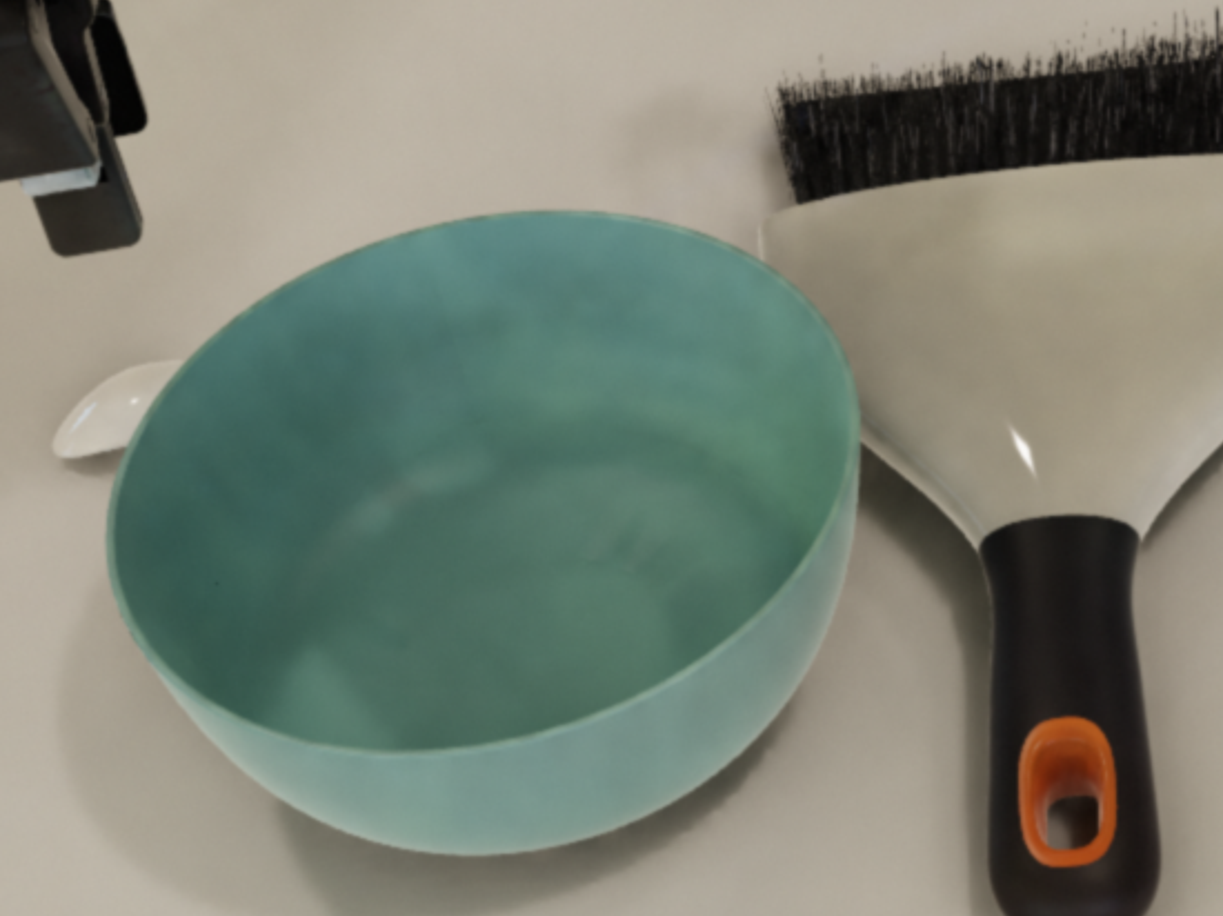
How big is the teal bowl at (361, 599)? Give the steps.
Actual size: about 17.4 cm
Opposite edges: (107, 532), (853, 532)
Apparent size = 853 - 107 = 746 px
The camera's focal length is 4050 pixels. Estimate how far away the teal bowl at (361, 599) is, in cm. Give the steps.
Distance from the camera = focal length * actual size / apparent size = 4050 * 17.4 / 746 = 94.5 cm
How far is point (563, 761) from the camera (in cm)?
85.1
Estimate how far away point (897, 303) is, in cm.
97.0
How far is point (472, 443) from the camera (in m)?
0.987
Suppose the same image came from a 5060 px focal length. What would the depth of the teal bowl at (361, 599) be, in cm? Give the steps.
Distance from the camera = focal length * actual size / apparent size = 5060 * 17.4 / 746 = 118.0 cm
